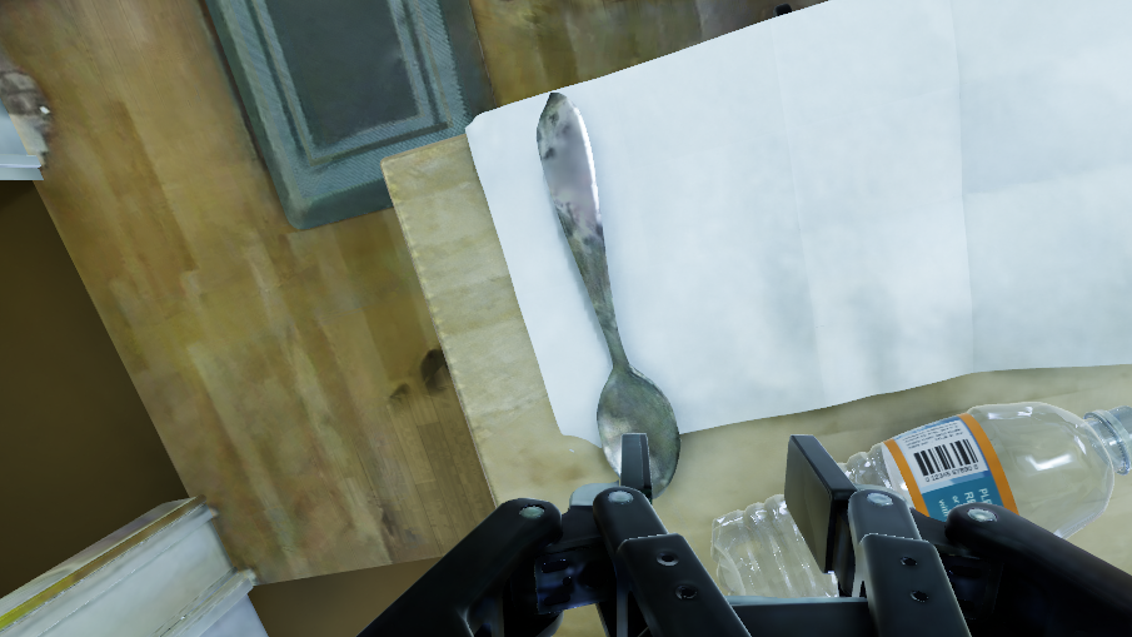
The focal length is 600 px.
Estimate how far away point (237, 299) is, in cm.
133.6
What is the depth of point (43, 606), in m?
1.147
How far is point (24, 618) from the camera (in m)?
1.112
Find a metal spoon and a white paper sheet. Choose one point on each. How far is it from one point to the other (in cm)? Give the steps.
Metal spoon: pixel (584, 233), depth ≈ 27.9 cm
White paper sheet: pixel (1003, 173), depth ≈ 25.6 cm
Difference across the image ≈ 18.0 cm
Depth difference = 27.9 − 25.6 = 2.3 cm
Distance = √(difference across the image² + depth difference²) = √(18.0² + 2.3²) = 18.1 cm
